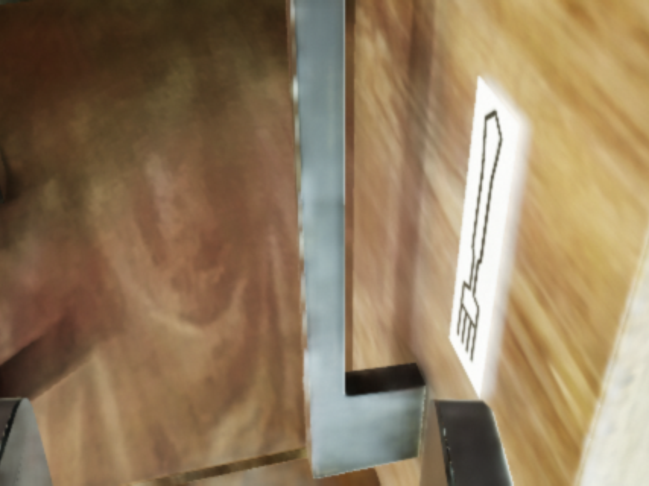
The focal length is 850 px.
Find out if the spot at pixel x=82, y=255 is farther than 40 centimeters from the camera Yes.
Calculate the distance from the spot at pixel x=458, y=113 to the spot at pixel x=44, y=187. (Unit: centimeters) 42.4
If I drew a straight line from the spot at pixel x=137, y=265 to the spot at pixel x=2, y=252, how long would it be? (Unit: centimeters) 8.4
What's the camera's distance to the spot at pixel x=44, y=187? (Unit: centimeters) 55.0
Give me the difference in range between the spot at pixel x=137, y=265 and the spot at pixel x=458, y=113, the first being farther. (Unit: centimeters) 30.8
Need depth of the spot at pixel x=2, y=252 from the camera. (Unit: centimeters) 50.0
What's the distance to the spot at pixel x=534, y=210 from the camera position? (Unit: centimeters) 15.3
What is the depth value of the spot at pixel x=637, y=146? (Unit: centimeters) 11.7
